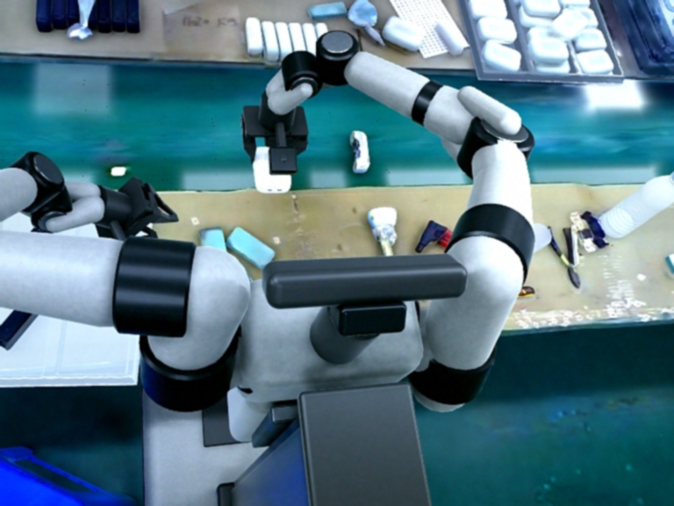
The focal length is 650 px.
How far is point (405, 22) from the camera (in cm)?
146.6
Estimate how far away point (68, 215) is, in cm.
89.5
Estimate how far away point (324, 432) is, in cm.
58.3
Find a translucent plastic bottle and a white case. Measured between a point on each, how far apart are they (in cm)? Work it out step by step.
Translucent plastic bottle: at (622, 217), depth ≈ 132.5 cm
White case: at (401, 33), depth ≈ 145.0 cm
Offset in the image plane ≈ 60.7 cm
Depth offset = 145.0 - 132.5 = 12.5 cm
Straight-line distance = √(offset in the image plane² + depth offset²) = √(60.7² + 12.5²) = 62.0 cm
